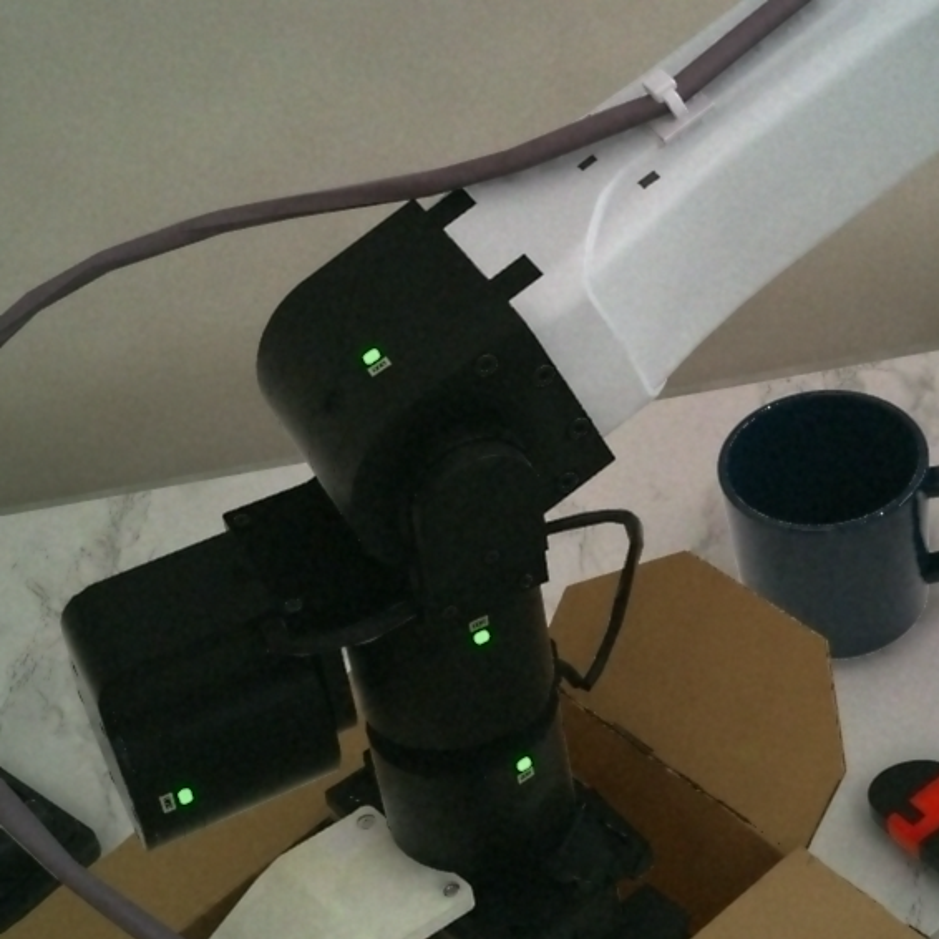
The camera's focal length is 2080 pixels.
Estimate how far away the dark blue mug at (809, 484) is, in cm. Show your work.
True size ≈ 10.9 cm
Edges: (738, 424), (928, 584)
Apparent size = √((928 − 738)² + (584 − 424)²) = 248 px
Depth = focal length × true size / apparent size = 2080 × 10.9 / 248 = 91.4 cm
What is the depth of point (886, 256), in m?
1.11
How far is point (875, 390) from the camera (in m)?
1.05
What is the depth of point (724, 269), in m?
0.53
